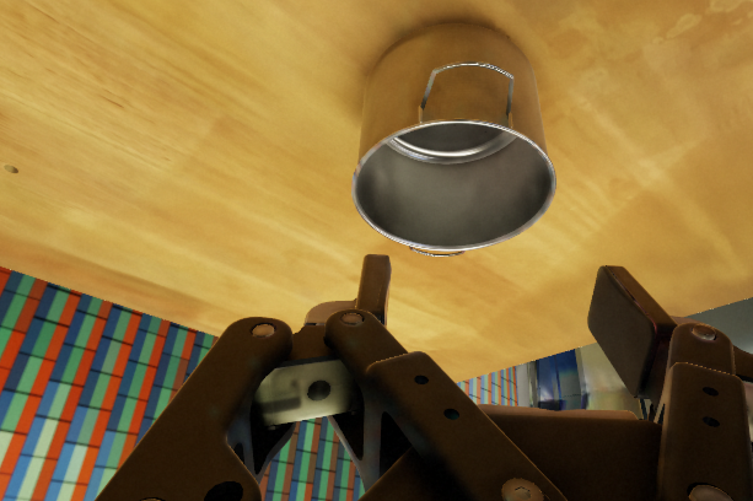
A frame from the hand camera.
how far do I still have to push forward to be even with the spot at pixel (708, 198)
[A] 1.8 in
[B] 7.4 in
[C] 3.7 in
[B]

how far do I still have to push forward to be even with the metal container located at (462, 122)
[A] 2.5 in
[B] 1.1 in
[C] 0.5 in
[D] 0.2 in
[A]

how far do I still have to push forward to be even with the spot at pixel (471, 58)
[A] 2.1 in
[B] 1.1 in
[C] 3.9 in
[C]

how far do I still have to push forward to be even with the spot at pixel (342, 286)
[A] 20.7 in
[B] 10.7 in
[B]

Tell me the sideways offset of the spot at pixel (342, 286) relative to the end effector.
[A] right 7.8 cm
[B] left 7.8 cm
[B]

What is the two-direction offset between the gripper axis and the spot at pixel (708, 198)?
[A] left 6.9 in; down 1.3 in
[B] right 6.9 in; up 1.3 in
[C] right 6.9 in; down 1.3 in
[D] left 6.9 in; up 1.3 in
[C]

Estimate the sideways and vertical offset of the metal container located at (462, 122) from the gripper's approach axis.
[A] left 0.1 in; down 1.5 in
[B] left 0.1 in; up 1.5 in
[B]

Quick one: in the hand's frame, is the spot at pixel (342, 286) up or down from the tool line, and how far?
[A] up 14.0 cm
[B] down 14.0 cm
[B]

